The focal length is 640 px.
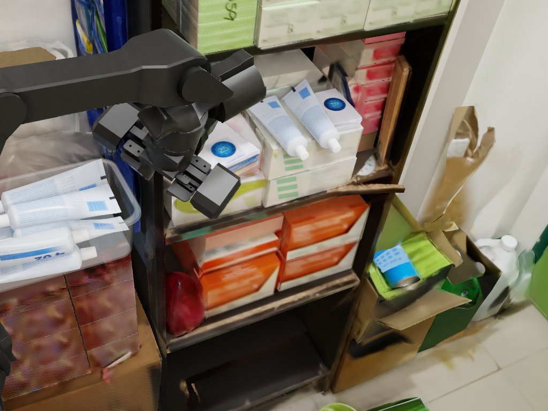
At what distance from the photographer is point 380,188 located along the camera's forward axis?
1.222 metres

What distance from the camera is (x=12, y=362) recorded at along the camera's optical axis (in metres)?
1.002

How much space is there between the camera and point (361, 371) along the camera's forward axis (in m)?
1.818

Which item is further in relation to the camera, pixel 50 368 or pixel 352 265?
pixel 352 265

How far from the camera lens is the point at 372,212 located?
1.363 metres

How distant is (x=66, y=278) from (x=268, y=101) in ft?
1.480

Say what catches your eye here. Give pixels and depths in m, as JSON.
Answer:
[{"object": "white tube", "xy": [266, 109], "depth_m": 1.084}, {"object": "lime green carton", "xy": [431, 264], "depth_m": 1.560}]

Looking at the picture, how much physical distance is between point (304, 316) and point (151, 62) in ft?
4.426

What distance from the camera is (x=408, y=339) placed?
1838mm

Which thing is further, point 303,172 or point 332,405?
point 332,405

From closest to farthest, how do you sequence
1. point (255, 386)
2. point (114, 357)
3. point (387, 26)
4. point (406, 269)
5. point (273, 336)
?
1. point (387, 26)
2. point (114, 357)
3. point (406, 269)
4. point (255, 386)
5. point (273, 336)

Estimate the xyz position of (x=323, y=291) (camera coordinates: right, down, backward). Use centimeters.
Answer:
(11.3, 19.7, -145.2)

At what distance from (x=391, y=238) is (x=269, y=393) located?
1.722 feet

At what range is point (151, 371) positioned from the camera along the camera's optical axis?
116.2 cm

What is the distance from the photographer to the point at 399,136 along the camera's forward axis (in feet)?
3.949

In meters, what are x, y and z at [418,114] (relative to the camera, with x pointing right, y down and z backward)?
(0.259, -0.164, -1.142)

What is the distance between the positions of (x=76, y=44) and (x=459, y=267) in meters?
1.344

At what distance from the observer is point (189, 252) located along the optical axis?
135.3 cm
